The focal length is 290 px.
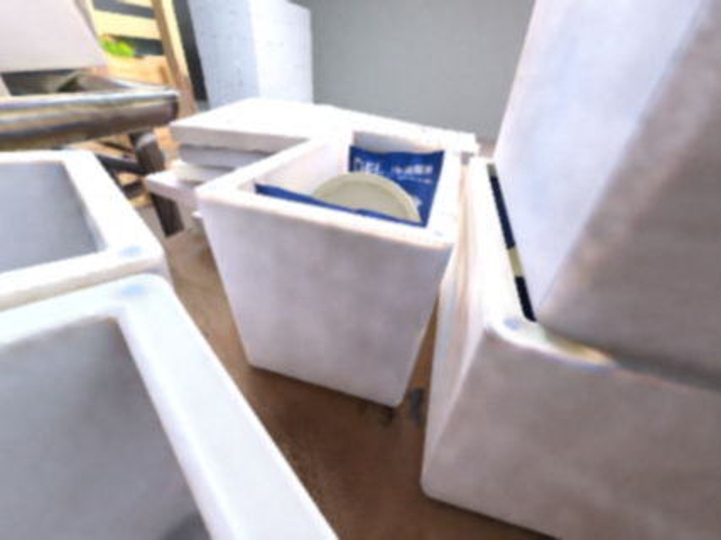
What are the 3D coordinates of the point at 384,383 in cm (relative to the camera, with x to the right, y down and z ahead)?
(1.8, 8.3, 21.4)

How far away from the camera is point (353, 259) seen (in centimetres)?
15.6

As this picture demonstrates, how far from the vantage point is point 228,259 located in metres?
0.185

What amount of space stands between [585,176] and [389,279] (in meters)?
0.096

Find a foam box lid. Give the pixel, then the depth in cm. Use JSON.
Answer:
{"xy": [298, 127], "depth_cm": 33.5}

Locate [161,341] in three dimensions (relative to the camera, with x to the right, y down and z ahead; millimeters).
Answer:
(-51, 18, 79)

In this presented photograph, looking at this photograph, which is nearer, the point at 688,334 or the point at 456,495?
the point at 688,334

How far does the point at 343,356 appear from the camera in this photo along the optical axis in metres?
0.209

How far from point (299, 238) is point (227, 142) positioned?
0.208 meters

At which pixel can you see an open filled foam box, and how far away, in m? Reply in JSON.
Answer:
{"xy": [336, 321], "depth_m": 0.189}

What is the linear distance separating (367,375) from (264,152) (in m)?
0.253

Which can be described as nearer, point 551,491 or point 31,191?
point 551,491

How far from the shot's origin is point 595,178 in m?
0.075

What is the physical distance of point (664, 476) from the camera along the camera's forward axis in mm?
107

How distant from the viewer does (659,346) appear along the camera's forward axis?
0.271 feet

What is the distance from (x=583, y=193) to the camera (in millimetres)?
79

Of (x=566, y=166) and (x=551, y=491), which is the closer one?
(x=566, y=166)

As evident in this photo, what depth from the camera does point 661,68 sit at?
0.185 feet

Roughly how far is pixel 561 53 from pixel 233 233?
186 millimetres
